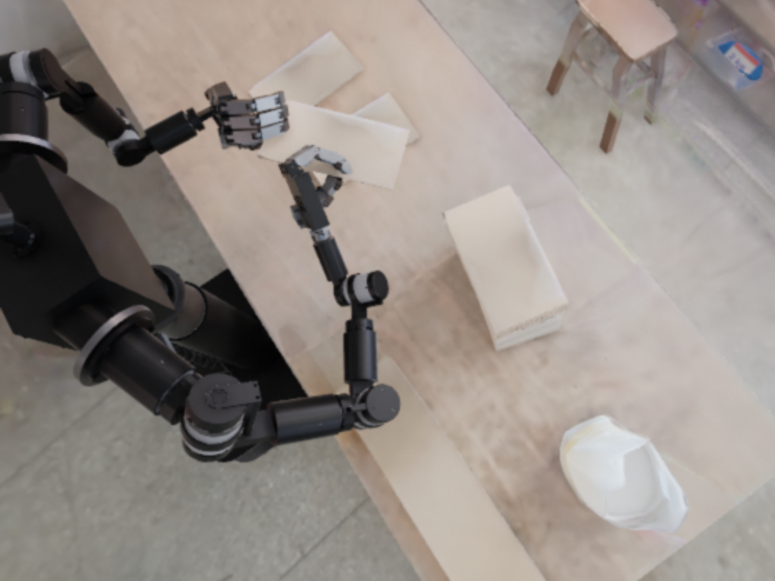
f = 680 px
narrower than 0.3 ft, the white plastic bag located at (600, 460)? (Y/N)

N

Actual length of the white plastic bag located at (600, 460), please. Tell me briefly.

1.0 ft.

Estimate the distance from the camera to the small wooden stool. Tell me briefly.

The depth is 7.4 ft.

